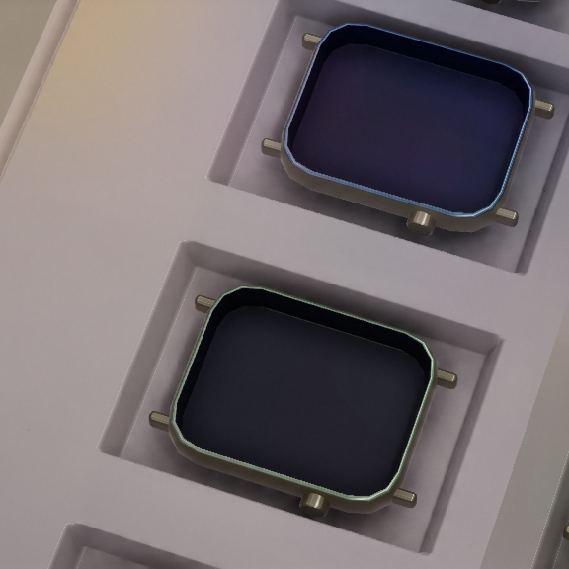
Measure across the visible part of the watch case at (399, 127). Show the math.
Real size ~ 4.7 cm
Opposite edges: (297, 93), (517, 167)
Size in pixels = sqrt((517 - 297)**2 + (167 - 93)**2) = 232 px
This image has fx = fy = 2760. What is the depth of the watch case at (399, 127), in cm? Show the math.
Depth = focal length * real size / size in pixels = 2760 * 4.7 / 232 = 55.9 cm
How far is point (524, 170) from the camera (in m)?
0.566
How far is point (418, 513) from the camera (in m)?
0.533
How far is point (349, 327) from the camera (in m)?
0.542
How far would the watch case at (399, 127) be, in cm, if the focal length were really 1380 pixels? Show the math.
Depth = focal length * real size / size in pixels = 1380 * 4.7 / 232 = 28.0 cm
